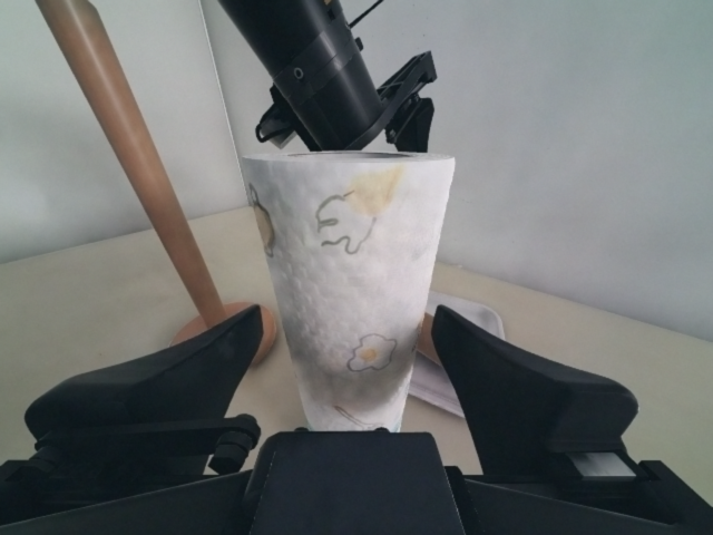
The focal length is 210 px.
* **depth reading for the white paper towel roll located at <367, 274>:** 68 millimetres.
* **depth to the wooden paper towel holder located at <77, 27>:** 126 millimetres.
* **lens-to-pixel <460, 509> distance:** 27 millimetres.
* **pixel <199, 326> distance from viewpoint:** 295 millimetres.
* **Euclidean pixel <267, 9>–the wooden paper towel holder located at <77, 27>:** 129 millimetres.
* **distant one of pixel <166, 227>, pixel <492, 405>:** Pixel <166, 227>.
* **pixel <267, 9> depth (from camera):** 102 millimetres.
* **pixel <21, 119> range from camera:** 431 millimetres.
